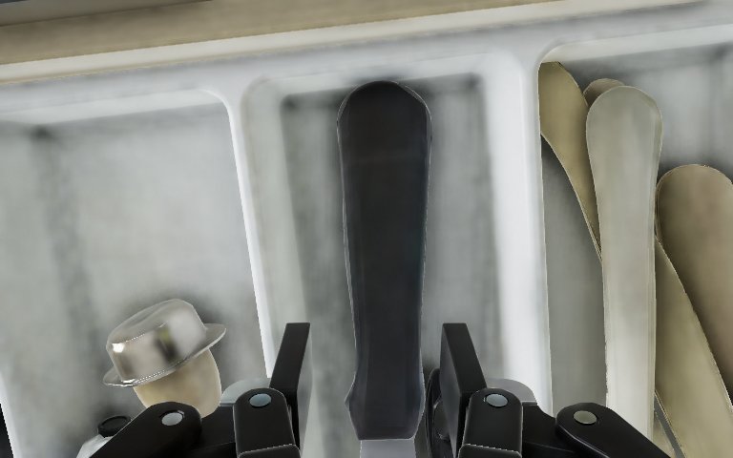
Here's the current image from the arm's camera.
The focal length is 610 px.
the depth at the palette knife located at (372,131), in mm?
Approx. 220 mm.
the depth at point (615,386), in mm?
Approx. 216 mm.
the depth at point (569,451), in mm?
Approx. 131 mm.
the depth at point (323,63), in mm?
Approx. 192 mm.
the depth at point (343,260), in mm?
Approx. 251 mm.
